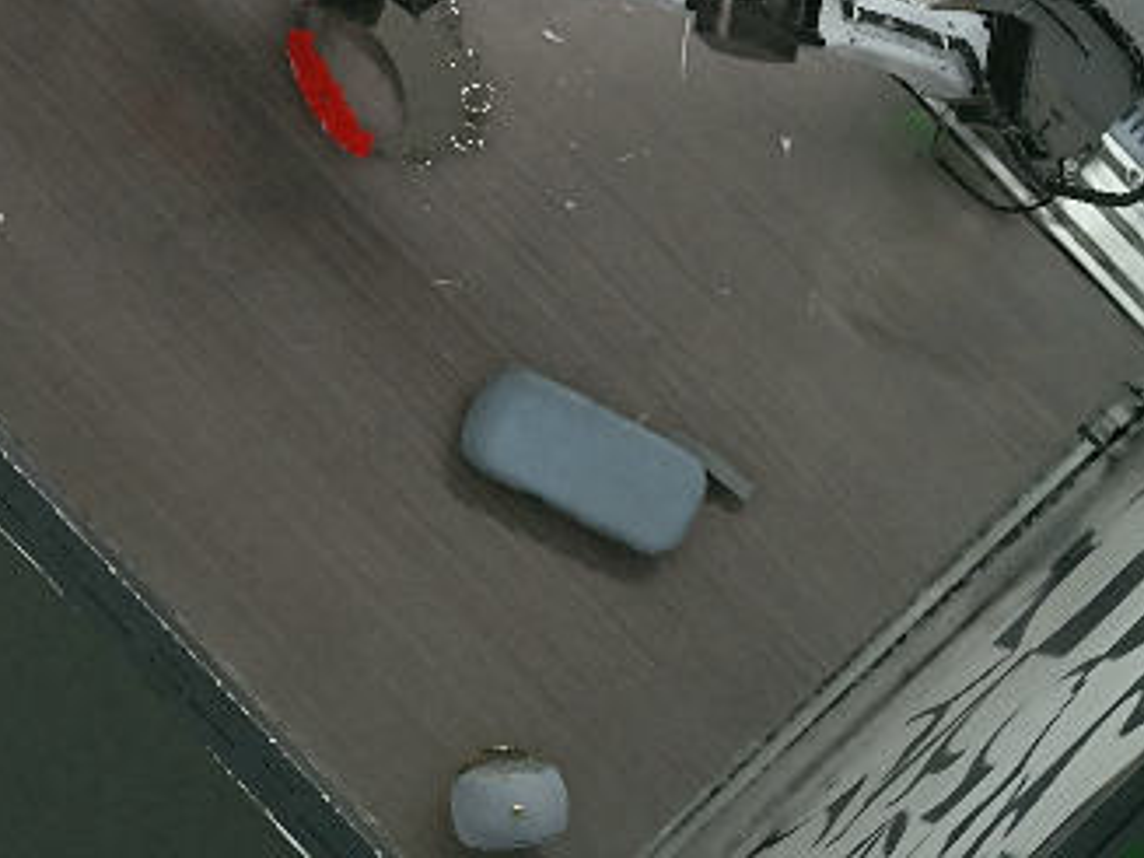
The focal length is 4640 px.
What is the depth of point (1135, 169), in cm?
369.0
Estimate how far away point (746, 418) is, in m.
3.67
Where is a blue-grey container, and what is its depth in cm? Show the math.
Location: (641, 474)
Edges: (476, 400), (697, 511)
Size in the image = √((697 − 476)² + (511 − 400)²) = 247 px
True size ≈ 19.3 cm
Distance = focal length × true size / size in the image = 4640 × 19.3 / 247 = 362.6 cm
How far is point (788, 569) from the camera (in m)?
3.66
